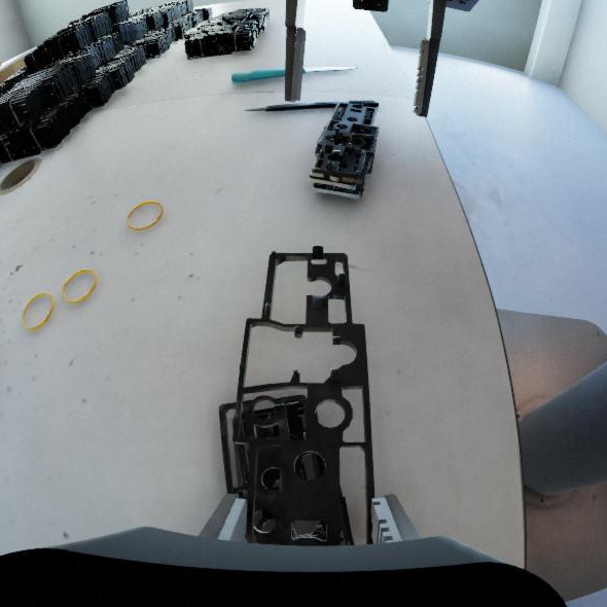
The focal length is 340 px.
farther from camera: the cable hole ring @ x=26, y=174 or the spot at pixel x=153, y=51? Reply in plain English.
The farther one is the spot at pixel x=153, y=51.

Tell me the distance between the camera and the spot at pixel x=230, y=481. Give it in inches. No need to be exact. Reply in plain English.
It's 5 inches away.

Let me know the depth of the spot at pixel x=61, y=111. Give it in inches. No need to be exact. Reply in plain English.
It's roughly 12 inches from the lens.

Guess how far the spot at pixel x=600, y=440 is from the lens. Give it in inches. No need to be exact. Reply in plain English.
That's 10 inches.

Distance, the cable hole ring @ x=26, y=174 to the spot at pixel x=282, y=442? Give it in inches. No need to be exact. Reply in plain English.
It's about 19 inches.

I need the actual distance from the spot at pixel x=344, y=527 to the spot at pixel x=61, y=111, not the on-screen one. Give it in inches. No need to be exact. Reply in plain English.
I get 20 inches.

